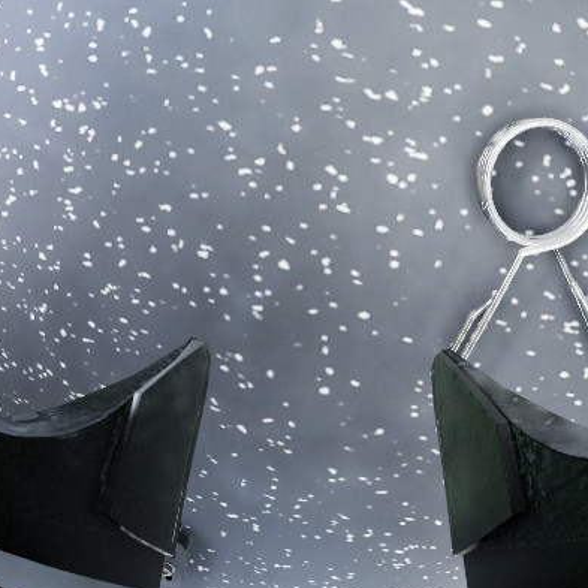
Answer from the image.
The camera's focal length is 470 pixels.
Going straight from the surface at (23, 21) to the surface at (433, 216) covers 24.1 cm.
The camera sees the silver spring clip at (584, 208) at a depth of 18.2 cm.
The estimated depth of the surface at (534, 201) from the camera is 19.6 cm.
Between the surface at (147, 265) and the surface at (521, 201), the one more in the foreground is the surface at (521, 201).
Given the surface at (159, 217) and the surface at (482, 534), the farther one from the lens is the surface at (159, 217).
